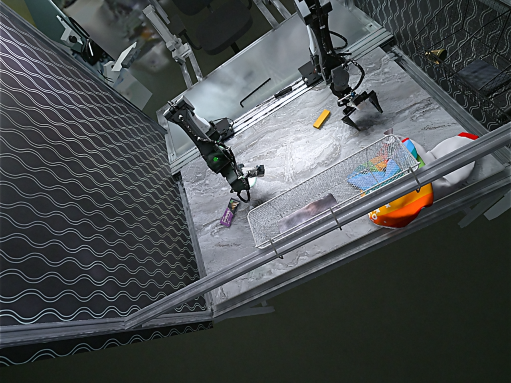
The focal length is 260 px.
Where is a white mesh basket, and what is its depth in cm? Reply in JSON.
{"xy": [414, 168], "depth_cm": 55.8}
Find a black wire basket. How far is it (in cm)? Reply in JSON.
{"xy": [483, 95], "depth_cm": 58.2}
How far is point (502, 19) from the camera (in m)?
0.650
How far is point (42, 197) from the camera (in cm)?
67.8
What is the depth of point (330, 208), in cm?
55.9
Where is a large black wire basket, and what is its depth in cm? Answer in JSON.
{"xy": [417, 50], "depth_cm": 74.4}
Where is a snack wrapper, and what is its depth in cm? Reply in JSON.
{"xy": [235, 203], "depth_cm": 115.7}
